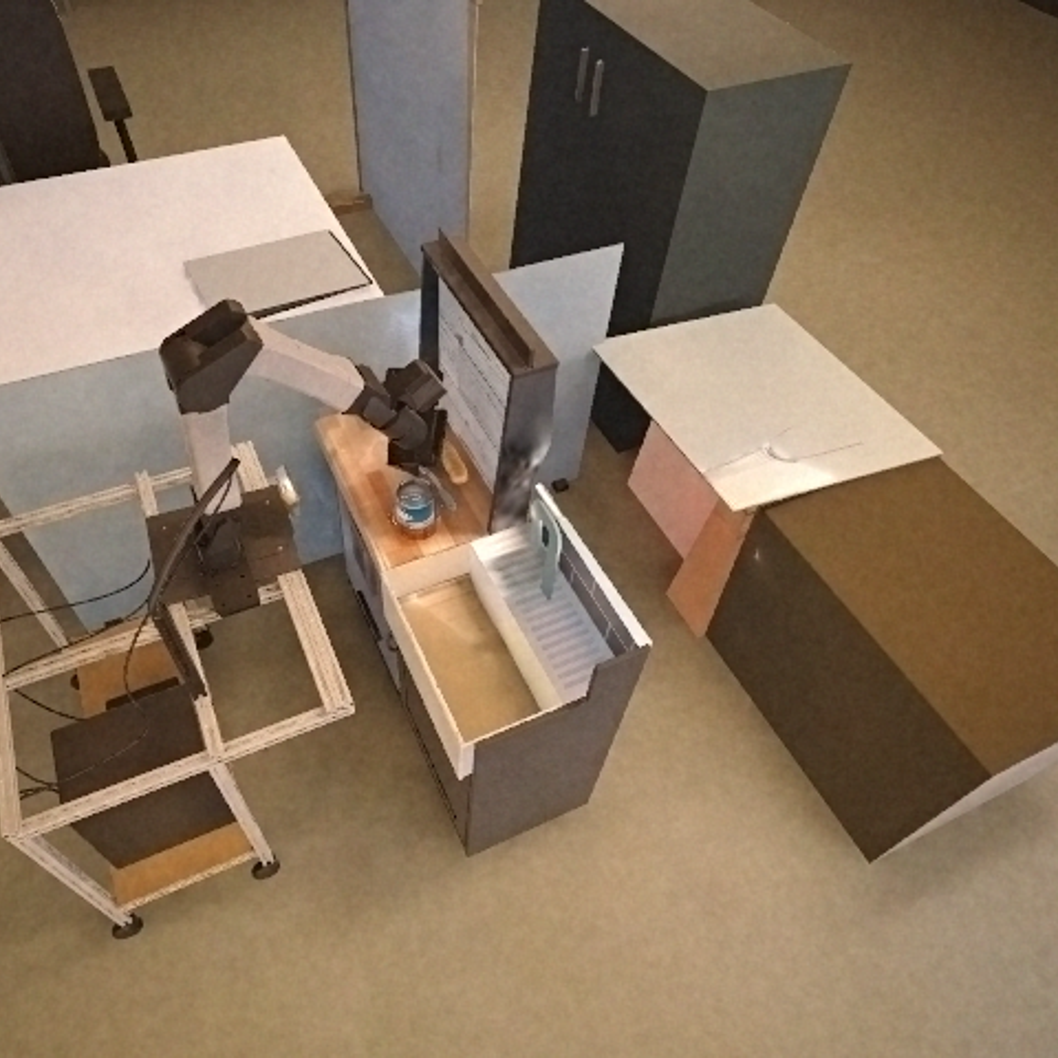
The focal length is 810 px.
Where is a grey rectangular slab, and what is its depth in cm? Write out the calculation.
Position in the image: (305, 261)
Endpoints: (202, 294), (354, 260)
Size in pixels = √((354 - 202)² + (294 - 260)²) = 156 px
Actual size ≈ 30.4 cm
Depth = focal length · actual size / size in pixels = 810 · 30.4 / 156 = 157.8 cm
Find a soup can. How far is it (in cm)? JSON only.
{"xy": [419, 503], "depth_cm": 137.6}
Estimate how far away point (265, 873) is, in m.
1.550
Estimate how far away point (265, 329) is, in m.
1.024
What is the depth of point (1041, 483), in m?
2.271
